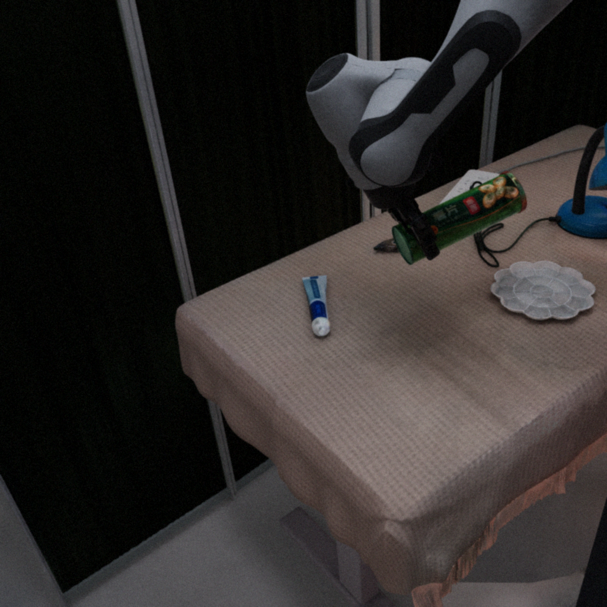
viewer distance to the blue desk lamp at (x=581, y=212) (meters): 1.38
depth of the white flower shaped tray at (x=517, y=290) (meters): 1.23
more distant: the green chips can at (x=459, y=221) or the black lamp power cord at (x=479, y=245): black lamp power cord
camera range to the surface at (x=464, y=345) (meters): 1.13
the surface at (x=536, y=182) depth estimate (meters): 1.57
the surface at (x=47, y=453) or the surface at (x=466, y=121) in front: surface at (x=47, y=453)
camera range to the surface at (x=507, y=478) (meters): 1.00
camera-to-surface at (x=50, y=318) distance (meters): 1.25
